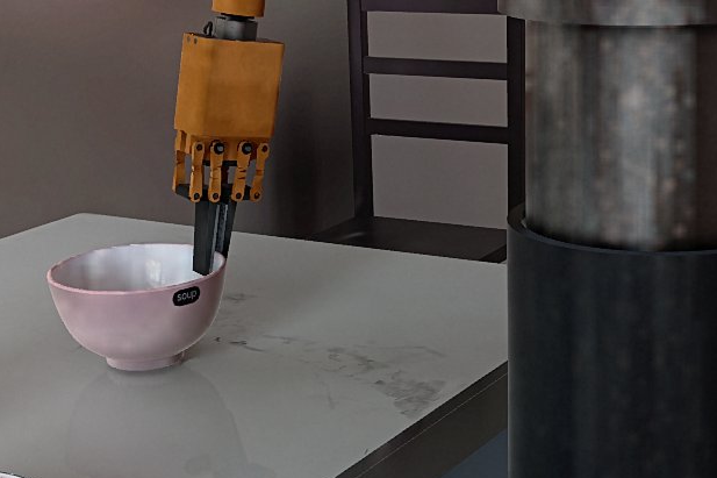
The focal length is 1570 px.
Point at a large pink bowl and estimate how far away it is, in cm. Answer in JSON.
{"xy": [112, 319], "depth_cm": 127.5}
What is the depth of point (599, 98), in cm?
74.8
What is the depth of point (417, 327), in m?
1.43
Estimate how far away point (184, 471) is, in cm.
112.3
